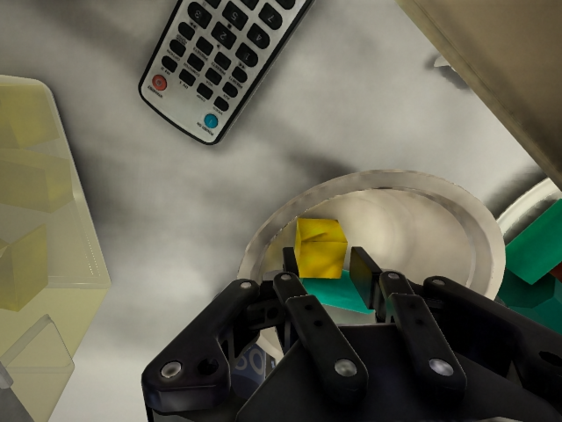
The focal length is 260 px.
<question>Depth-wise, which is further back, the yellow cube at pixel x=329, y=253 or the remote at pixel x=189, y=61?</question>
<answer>The yellow cube</answer>
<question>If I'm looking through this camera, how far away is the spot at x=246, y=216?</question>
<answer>About 19.6 cm</answer>
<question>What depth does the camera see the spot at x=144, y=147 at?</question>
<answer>About 17.1 cm</answer>
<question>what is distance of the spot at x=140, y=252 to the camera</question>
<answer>About 20.8 cm</answer>
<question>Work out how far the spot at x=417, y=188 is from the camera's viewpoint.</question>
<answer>About 12.4 cm</answer>
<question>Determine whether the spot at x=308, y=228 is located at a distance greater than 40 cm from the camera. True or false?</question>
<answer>False</answer>
